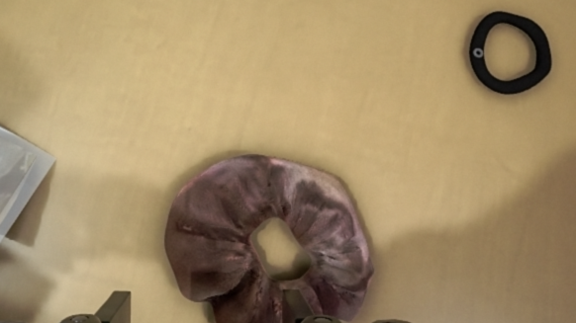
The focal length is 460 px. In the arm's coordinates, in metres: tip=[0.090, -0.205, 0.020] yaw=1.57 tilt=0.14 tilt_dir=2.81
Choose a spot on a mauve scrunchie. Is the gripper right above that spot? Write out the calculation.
Mauve scrunchie: pixel (254, 183)
Spot straight below the gripper: (207, 297)
Offset right in the picture ~ 0.024 m
Offset up in the picture ~ 0.055 m
Picture right, in the arm's axes = (cos(yaw), sin(yaw)) = (cos(1.57), sin(1.57)) = (0.001, 1.000)
Picture up, in the arm's axes = (-sin(yaw), cos(yaw)) = (-1.000, 0.001)
Move = offset right * picture right + offset up * picture up = 0.024 * (0.001, 1.000) + 0.055 * (-1.000, 0.001) = (-0.055, 0.024) m
New position = tip + move = (0.090, -0.205) + (-0.055, 0.024) = (0.035, -0.181) m
Distance to move = sqrt((-0.055)**2 + 0.024**2) = 0.060 m
Lined up (within 0.02 m)? 0.060 >= 0.02, so no
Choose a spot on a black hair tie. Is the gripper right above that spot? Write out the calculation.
Black hair tie: pixel (478, 59)
Spot straight below the gripper: (207, 297)
Offset right in the picture ~ 0.163 m
Offset up in the picture ~ 0.131 m
Picture right, in the arm's axes = (cos(yaw), sin(yaw)) = (cos(1.57), sin(1.57)) = (0.001, 1.000)
Picture up, in the arm's axes = (-sin(yaw), cos(yaw)) = (-1.000, 0.001)
Move = offset right * picture right + offset up * picture up = 0.163 * (0.001, 1.000) + 0.131 * (-1.000, 0.001) = (-0.131, 0.163) m
New position = tip + move = (0.090, -0.205) + (-0.131, 0.163) = (-0.041, -0.042) m
Distance to move = sqrt((-0.131)**2 + 0.163**2) = 0.209 m
Lined up (within 0.02 m)? 0.209 >= 0.02, so no
